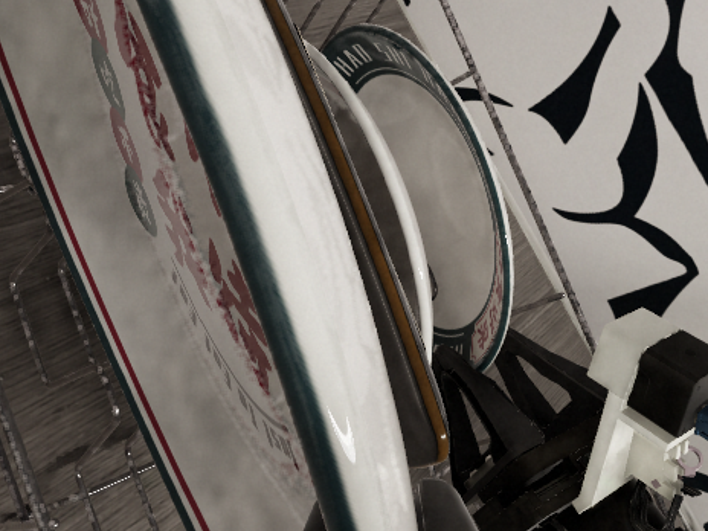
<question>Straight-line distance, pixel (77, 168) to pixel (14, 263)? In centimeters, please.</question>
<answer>20.4 cm or so.</answer>
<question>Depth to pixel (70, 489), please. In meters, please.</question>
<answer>Looks like 0.379 m.</answer>
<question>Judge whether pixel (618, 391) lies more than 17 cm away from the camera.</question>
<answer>Yes</answer>
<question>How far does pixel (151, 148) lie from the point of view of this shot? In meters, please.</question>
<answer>Its depth is about 0.164 m.</answer>
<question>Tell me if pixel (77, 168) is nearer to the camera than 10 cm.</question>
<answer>No</answer>
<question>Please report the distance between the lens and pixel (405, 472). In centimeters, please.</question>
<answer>About 7.1 cm.</answer>
